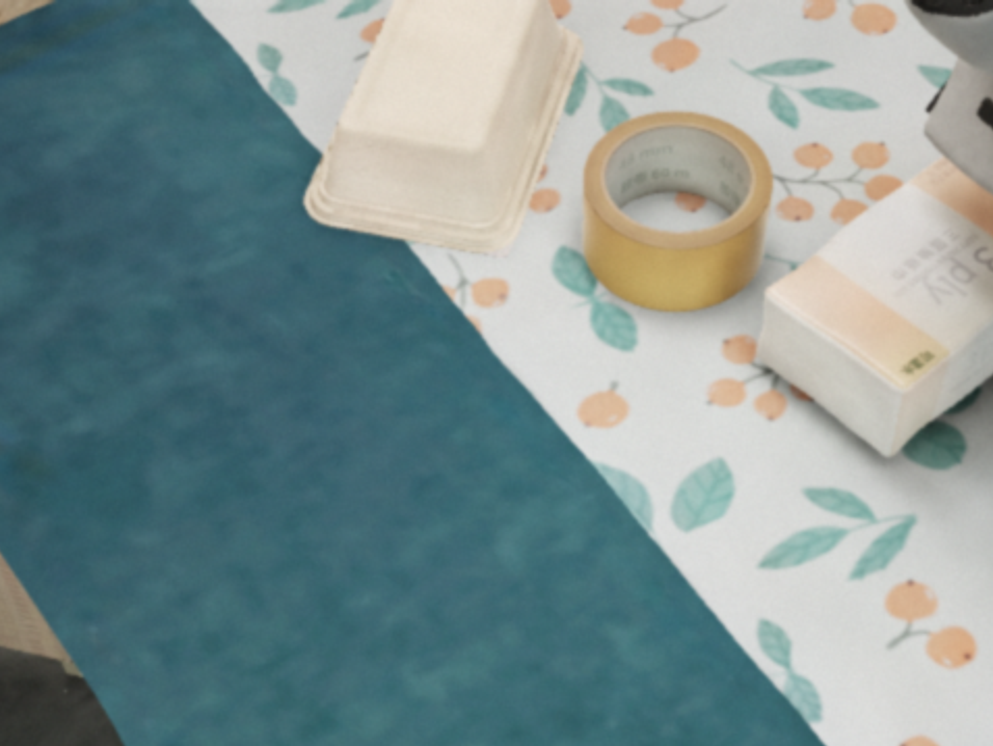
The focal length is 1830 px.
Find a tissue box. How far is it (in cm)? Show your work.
Location: (954, 302)
Endpoints: (855, 218), (985, 379)
Size in pixels = sqrt((985 - 855)^2 + (379 - 218)^2) = 207 px
Real size ≈ 10.4 cm
Distance = focal length * real size / size in pixels = 1830 * 10.4 / 207 = 91.9 cm
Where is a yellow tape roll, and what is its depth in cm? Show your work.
Location: (674, 163)
Endpoints: (673, 311), (680, 112)
Size in pixels = sqrt((680 - 673)^2 + (311 - 112)^2) = 199 px
Real size ≈ 10.9 cm
Distance = focal length * real size / size in pixels = 1830 * 10.9 / 199 = 100.2 cm
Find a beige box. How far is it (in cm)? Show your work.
Location: (416, 115)
Endpoints: (355, 83), (548, 153)
Size in pixels = sqrt((548 - 355)^2 + (153 - 83)^2) = 205 px
Real size ≈ 11.6 cm
Distance = focal length * real size / size in pixels = 1830 * 11.6 / 205 = 103.6 cm
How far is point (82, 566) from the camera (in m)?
0.873
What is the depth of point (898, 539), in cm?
87.5
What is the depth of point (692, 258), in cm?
92.4
